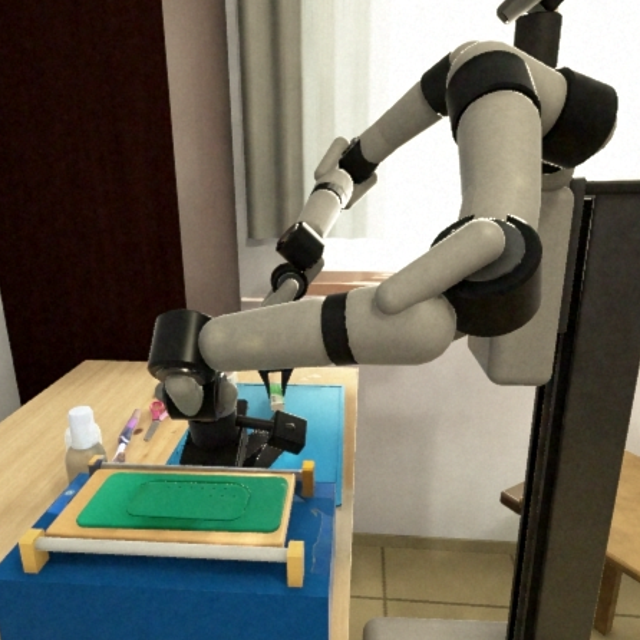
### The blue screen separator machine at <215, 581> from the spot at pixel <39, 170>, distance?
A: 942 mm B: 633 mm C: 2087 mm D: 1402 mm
A

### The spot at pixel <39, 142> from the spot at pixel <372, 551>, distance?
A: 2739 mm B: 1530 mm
B

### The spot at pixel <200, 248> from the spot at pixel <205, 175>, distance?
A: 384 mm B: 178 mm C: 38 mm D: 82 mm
B

